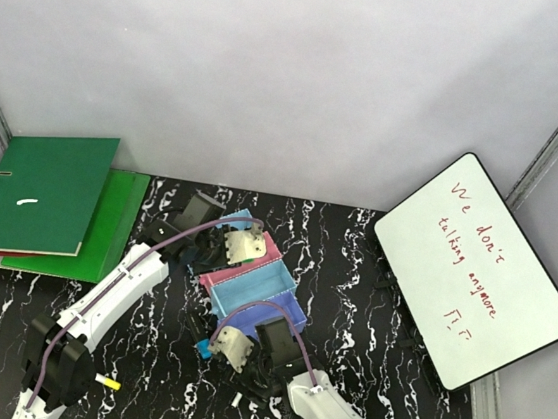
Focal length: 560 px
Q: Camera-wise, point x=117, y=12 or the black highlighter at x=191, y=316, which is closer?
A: Point x=117, y=12.
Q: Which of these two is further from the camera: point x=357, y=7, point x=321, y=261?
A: Point x=321, y=261.
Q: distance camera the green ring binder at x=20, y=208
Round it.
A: 1.21 m.
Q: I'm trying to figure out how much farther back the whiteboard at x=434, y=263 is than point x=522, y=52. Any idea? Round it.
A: 0.22 m.
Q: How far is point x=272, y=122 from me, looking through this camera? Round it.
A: 1.22 m.
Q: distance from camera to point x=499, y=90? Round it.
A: 1.07 m.
